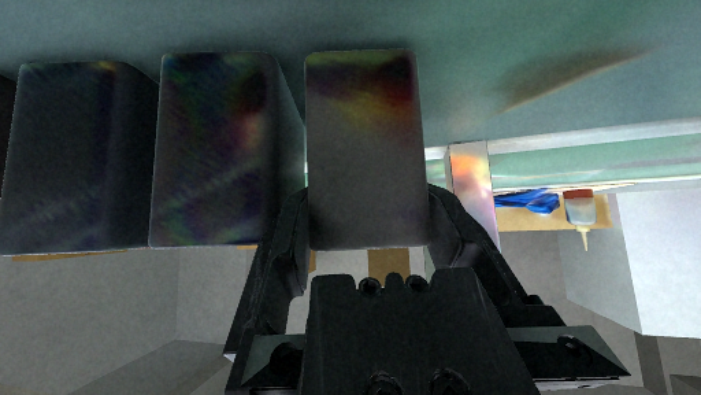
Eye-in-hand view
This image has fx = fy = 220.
farther from viewpoint pixel 693,19 vs the blue rag at 536,198: the blue rag at 536,198
farther target (pixel 284,299, pixel 22,126): pixel 22,126
range pixel 284,299 to the blue rag at 536,198: 34.0 inches
pixel 295,221 distance to camera: 3.3 inches
pixel 222,29 depth from viewpoint: 3.7 inches
camera depth of pixel 415,2: 3.4 inches
